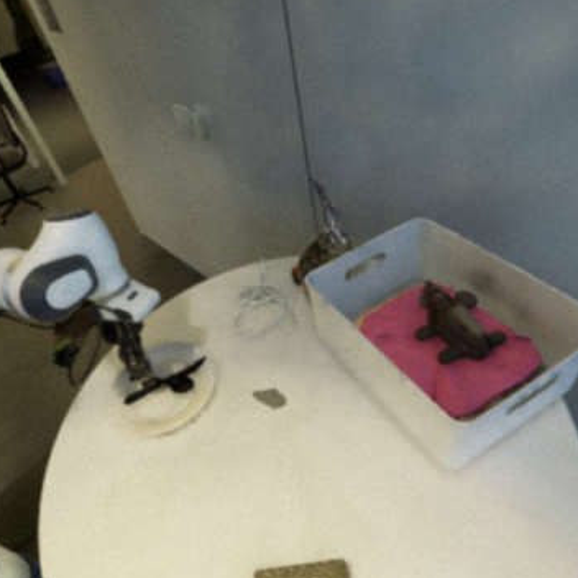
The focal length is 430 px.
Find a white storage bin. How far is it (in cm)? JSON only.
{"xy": [417, 242], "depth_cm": 89.0}
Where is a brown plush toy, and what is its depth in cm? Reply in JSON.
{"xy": [462, 332], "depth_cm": 66.3}
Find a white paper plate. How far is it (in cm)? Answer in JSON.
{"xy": [158, 417], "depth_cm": 82.4}
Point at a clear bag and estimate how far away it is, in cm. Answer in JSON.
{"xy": [335, 243], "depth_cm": 80.6}
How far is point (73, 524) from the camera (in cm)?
70.6
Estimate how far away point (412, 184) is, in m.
1.13
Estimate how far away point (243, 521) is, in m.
0.66
